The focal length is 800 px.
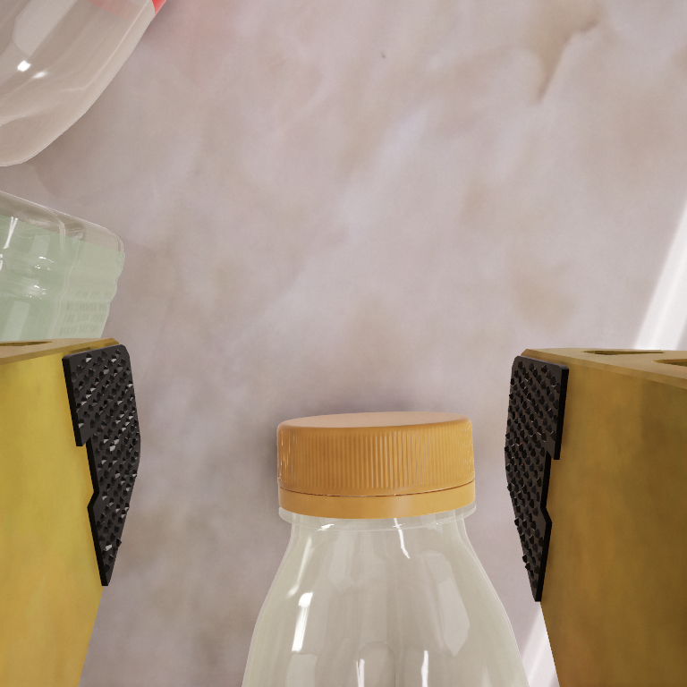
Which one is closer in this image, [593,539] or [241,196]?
[593,539]

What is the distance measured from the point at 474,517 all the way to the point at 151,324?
0.296ft

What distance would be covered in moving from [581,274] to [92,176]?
0.119 meters

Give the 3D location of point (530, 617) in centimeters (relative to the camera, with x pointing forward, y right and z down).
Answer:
(19.4, 4.5, 6.6)

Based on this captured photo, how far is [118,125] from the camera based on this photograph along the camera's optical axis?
0.190m

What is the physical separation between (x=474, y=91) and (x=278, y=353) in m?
0.078

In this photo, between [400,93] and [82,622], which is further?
[400,93]

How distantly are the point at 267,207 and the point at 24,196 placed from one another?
2.27 inches

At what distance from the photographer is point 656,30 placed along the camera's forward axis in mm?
192

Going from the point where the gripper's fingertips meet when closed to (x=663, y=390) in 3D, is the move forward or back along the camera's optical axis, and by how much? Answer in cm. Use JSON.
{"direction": "back", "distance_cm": 3.8}

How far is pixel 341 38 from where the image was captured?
0.626 feet

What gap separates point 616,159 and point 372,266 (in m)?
0.064

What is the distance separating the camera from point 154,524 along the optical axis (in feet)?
0.630

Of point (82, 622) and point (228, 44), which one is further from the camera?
point (228, 44)

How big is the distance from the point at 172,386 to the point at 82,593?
4.85 inches

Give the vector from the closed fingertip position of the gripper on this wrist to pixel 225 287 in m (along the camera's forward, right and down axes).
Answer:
(0.106, -0.026, -0.018)

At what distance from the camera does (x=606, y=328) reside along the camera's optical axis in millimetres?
193

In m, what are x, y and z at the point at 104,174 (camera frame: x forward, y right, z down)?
(0.190, -0.057, -0.040)

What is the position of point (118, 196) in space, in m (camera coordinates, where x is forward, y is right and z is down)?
(0.191, -0.053, -0.035)

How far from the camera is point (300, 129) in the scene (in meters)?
0.191

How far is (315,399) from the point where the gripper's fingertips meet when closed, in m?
0.108

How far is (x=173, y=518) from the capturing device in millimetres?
192

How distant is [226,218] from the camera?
0.191 metres

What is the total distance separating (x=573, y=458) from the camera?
0.212 feet

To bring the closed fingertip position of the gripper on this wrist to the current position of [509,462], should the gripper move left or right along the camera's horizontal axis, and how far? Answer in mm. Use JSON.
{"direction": "right", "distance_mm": 20}
